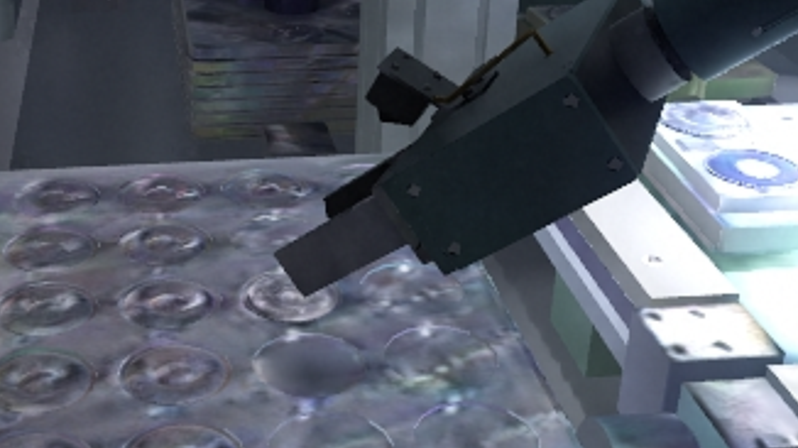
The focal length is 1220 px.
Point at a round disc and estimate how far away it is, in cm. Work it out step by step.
Position in the image: (138, 304)
Edges: (122, 303), (214, 303)
Size in the image = 214 - 122 = 92 px
Real size ~ 4.5 cm
Depth = focal length * real size / size in the image = 1220 * 4.5 / 92 = 59.7 cm
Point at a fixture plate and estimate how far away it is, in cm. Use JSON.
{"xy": [764, 209], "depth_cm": 61.7}
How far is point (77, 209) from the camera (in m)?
0.680
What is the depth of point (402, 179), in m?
0.452
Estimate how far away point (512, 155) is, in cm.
43.0
